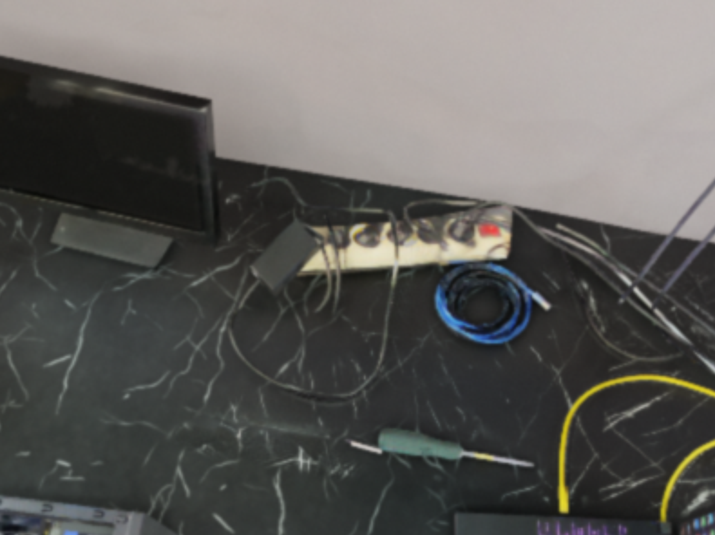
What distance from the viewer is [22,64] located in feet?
3.329

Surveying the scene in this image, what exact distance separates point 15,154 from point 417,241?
1.780 ft

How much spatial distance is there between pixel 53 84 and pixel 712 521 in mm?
884

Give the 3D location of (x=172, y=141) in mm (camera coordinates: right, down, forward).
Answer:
(-219, -149, 1029)

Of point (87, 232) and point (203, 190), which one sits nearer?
point (203, 190)

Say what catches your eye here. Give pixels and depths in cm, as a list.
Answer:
- dark gray power adapter (272, 259): 118.6 cm
- green screwdriver (413, 447): 111.0 cm
- blue cable coil (502, 290): 121.4 cm
- black monitor (114, 165): 108.1 cm

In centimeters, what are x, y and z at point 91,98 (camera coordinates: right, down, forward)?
(-31.1, -19.8, 100.9)

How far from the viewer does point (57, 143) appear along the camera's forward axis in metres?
1.077

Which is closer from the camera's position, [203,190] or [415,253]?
[203,190]

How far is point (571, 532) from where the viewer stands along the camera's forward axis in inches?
42.35

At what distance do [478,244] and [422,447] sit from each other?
29.1cm

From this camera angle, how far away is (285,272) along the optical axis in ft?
3.862

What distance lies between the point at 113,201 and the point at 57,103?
6.12 inches

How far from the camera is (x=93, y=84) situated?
999mm

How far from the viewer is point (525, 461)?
1.121 meters

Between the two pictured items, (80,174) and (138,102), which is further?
(80,174)

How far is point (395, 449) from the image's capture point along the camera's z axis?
3.657 feet

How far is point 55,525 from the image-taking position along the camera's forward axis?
1076mm
